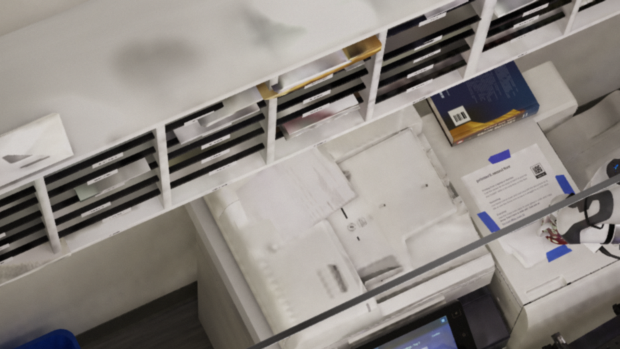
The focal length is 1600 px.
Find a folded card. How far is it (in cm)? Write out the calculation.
Position in the image: (40, 143)
Endpoints: (8, 132), (26, 174)
Size in pixels = sqrt((26 - 8)^2 + (174 - 132)^2) = 46 px
Actual size: about 9.0 cm
Distance = focal length * actual size / size in pixels = 1600 * 9.0 / 46 = 313.0 cm
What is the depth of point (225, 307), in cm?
420.6
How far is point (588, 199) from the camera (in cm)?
336.2
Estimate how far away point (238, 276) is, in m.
3.775
